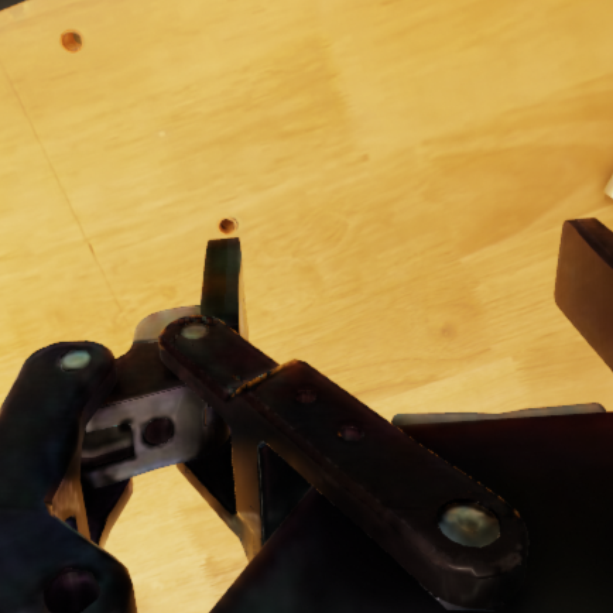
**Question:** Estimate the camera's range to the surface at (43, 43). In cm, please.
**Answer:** About 37.4 centimeters

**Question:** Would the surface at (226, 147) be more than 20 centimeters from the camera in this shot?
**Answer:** Yes

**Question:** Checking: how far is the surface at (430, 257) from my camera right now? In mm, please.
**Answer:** About 444 millimeters

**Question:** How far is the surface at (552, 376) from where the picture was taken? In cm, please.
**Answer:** About 48.5 centimeters

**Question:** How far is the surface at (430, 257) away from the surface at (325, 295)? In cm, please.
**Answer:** About 6.6 centimeters

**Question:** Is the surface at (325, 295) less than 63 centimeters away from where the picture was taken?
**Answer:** Yes

